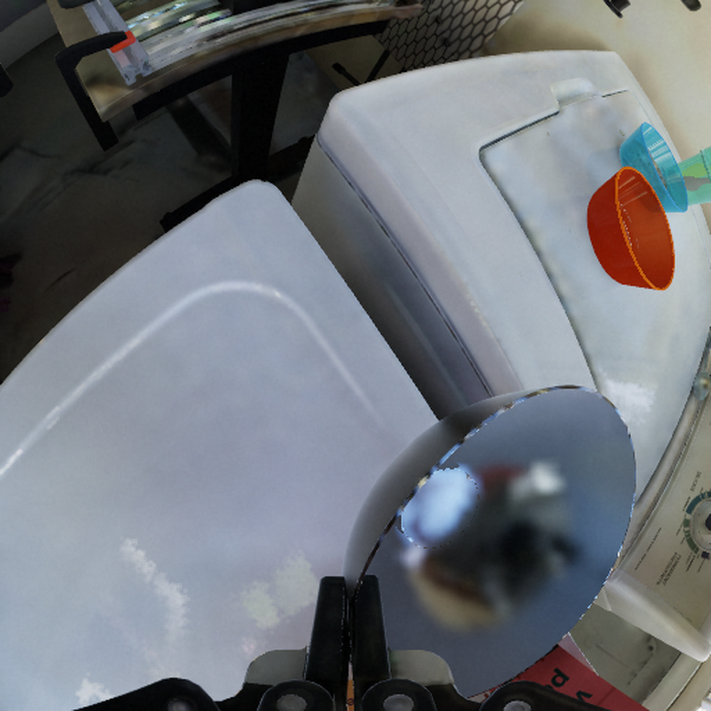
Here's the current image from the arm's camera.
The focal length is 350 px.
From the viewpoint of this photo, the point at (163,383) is 166 millimetres away.
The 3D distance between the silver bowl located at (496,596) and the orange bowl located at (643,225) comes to 373 millimetres.
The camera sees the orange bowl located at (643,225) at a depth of 264 millimetres.
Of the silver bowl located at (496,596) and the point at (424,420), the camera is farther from the point at (424,420).
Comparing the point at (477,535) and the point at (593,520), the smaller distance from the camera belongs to the point at (593,520).
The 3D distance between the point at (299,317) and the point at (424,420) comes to 96 millimetres.
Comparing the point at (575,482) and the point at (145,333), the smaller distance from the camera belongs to the point at (575,482).
